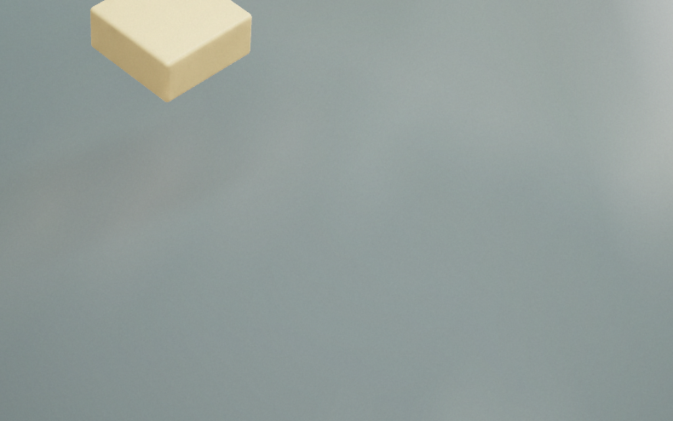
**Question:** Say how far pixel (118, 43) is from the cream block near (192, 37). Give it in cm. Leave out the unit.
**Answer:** 1.9

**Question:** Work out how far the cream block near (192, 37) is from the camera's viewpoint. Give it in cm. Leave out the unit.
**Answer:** 51.4

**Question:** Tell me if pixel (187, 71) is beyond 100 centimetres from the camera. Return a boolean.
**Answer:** false

